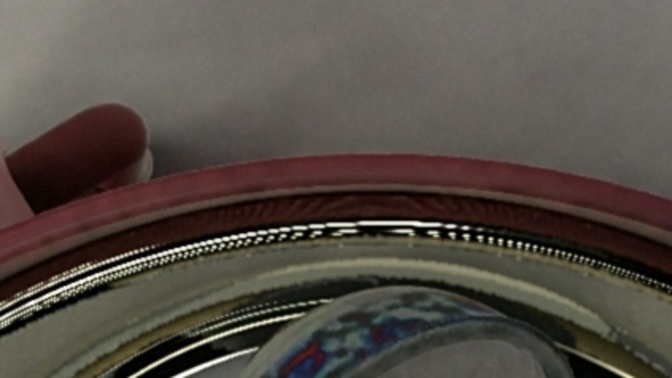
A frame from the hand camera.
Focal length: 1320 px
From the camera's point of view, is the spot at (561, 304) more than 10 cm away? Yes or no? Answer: Yes
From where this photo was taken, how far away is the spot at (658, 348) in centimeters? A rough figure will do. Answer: 15
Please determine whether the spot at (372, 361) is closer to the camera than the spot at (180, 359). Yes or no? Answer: Yes
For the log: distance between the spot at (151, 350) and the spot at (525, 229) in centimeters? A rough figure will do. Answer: 6
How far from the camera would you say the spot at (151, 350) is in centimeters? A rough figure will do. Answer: 16
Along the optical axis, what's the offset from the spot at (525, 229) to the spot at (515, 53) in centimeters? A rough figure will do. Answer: 6
